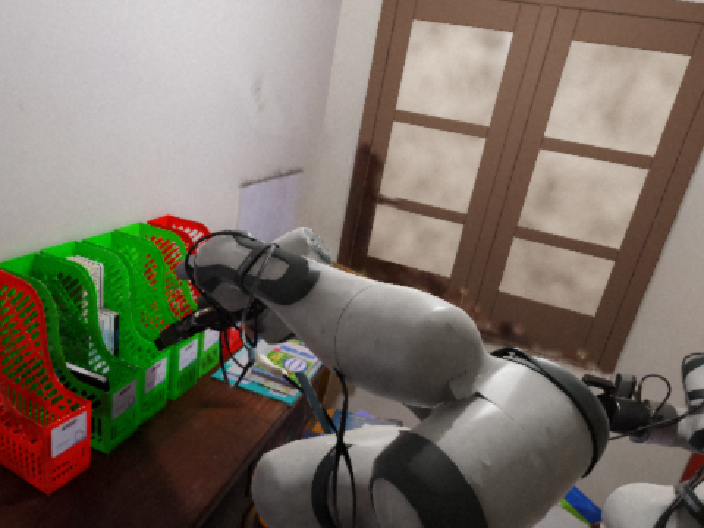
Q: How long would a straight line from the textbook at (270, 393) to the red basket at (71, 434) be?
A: 424 millimetres
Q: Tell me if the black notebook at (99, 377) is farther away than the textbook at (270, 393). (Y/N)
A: N
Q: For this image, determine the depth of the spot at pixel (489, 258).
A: 2061 millimetres
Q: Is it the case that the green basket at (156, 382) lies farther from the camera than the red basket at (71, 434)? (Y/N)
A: Y
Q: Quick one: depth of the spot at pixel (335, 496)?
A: 485 millimetres
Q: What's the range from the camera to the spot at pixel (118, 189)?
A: 1093 millimetres
